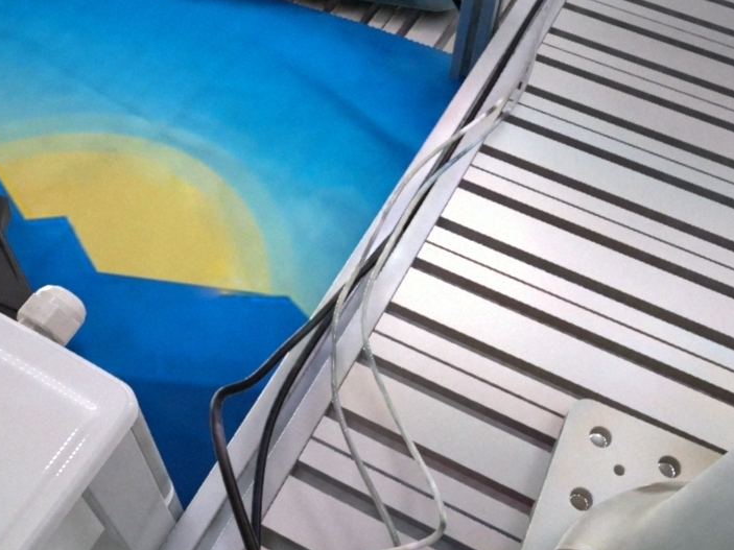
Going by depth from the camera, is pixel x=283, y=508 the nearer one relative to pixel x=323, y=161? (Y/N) Y
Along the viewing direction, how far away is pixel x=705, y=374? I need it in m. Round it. Approx. 0.48 m
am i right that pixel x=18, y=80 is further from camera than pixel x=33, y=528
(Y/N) Y
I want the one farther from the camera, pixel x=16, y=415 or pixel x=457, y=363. Pixel x=457, y=363
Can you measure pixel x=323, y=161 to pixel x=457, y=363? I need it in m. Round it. Approx. 0.26 m
